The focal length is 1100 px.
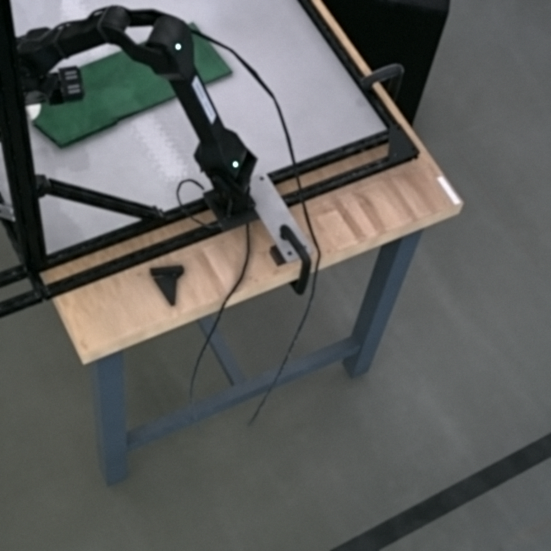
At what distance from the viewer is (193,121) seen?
1.787 m

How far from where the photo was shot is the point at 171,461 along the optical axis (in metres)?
2.540

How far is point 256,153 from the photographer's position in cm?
206.3

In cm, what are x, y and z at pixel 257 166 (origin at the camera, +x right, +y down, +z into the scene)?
(-3.3, -20.3, 204.7)

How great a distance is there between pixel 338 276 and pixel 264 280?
0.944 metres

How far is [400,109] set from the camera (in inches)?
117.44

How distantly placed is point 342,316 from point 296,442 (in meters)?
0.367

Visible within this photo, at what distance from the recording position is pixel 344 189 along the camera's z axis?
2.044 m

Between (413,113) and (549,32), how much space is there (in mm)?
690

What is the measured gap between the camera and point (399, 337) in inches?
109.17

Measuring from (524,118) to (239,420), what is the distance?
128.1cm

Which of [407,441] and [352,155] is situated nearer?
[352,155]

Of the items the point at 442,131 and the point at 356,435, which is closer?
the point at 356,435

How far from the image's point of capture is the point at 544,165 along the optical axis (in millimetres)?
3112

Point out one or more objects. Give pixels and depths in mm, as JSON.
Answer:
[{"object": "small dark bracket", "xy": [164, 284], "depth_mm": 1894}]

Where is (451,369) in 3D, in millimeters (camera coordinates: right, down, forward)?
(439, 234, 2741)

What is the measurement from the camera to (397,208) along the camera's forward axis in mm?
2033

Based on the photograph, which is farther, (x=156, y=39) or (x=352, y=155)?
(x=352, y=155)
